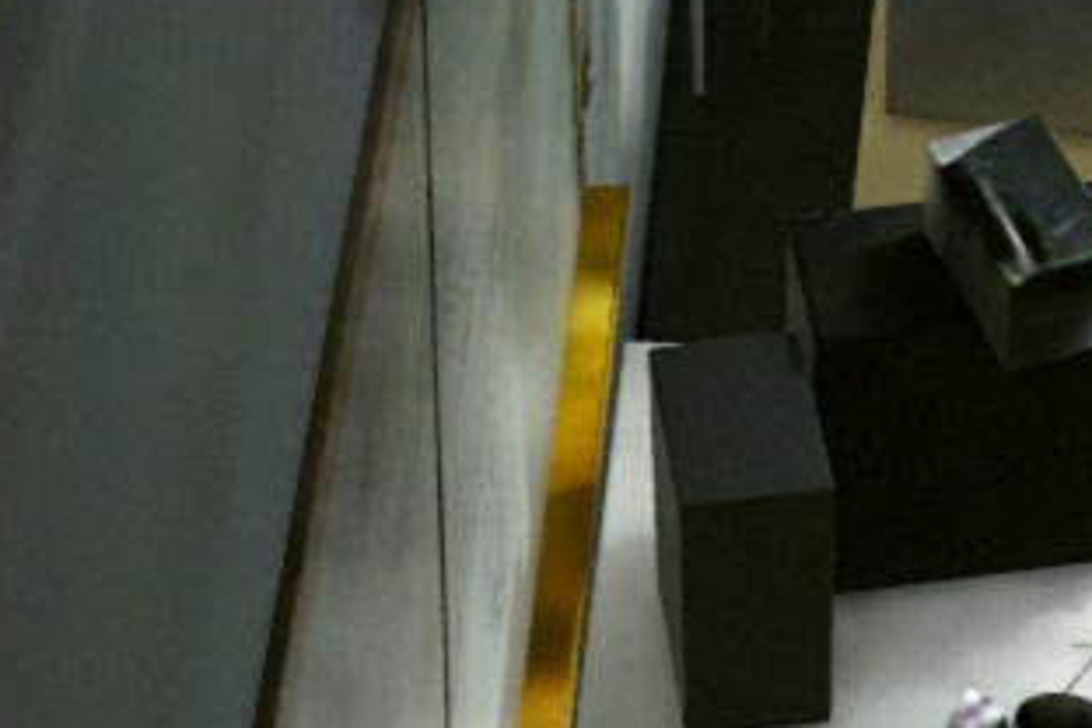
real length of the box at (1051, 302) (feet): 0.9
